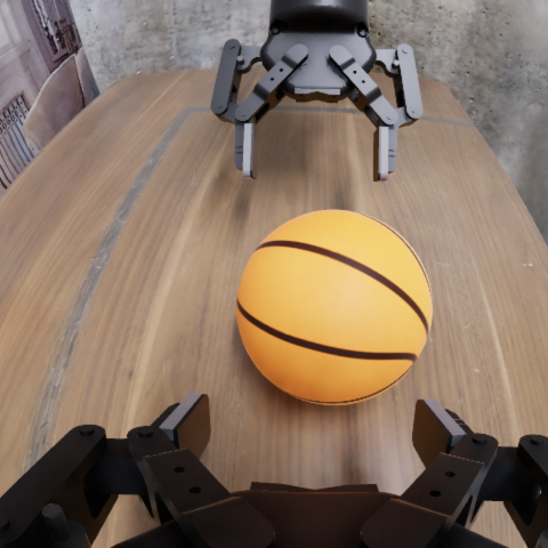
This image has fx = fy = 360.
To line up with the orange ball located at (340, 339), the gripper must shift right.
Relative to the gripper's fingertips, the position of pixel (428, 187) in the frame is higher.
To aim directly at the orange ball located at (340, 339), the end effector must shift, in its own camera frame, up.
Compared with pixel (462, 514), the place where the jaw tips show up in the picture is higher.
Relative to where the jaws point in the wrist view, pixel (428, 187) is 15.4 cm up.
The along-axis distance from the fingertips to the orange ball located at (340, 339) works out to 1.6 cm.
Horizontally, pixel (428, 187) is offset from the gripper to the right.
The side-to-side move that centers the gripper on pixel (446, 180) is 16.8 cm to the right.
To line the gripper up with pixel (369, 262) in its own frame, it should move 2.7 cm to the right and 6.5 cm up.
